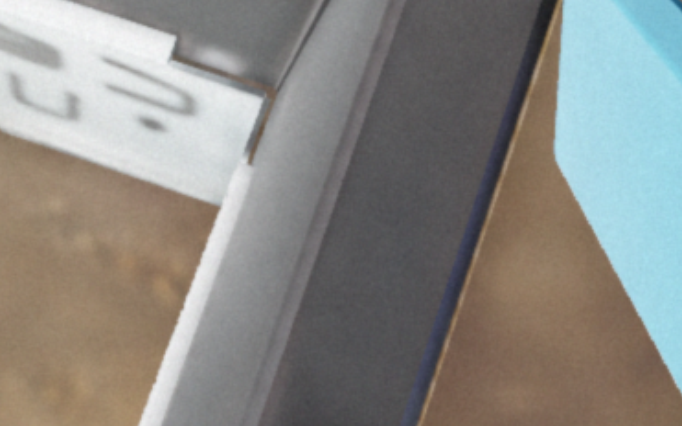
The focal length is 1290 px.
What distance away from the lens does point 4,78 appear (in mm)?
153

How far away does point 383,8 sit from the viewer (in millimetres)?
115

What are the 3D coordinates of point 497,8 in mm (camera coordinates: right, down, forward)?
(14, -18, 114)

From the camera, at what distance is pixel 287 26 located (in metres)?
0.13

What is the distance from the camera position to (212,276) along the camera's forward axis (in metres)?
0.13

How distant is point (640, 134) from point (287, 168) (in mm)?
54

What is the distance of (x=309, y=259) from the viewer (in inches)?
4.33

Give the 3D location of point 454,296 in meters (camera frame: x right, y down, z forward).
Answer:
(0.010, 0.007, 0.110)

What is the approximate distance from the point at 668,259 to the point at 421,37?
0.05 meters

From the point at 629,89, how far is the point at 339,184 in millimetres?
41

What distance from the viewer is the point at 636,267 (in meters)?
0.07

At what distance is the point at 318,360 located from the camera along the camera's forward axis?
0.11 m

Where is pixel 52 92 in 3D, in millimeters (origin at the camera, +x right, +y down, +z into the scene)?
(-34, -14, 152)

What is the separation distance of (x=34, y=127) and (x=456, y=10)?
0.07 meters

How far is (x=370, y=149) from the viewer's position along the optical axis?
4.39 inches

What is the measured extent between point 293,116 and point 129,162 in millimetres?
40

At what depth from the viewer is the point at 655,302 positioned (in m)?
0.07
